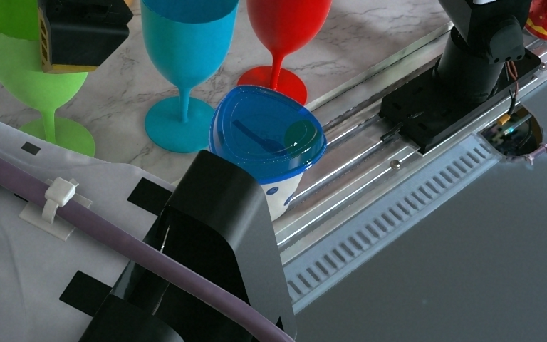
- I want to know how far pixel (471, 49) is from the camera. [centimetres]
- 73.3 cm
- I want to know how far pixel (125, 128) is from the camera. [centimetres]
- 75.4 cm
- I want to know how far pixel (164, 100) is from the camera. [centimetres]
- 77.9 cm
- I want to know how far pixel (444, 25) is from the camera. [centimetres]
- 91.8 cm
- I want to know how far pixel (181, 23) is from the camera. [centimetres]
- 61.1 cm
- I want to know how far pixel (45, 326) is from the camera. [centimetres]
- 21.4 cm
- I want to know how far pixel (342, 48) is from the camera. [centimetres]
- 86.8 cm
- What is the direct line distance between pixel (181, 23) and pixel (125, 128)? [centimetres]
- 17.7 cm
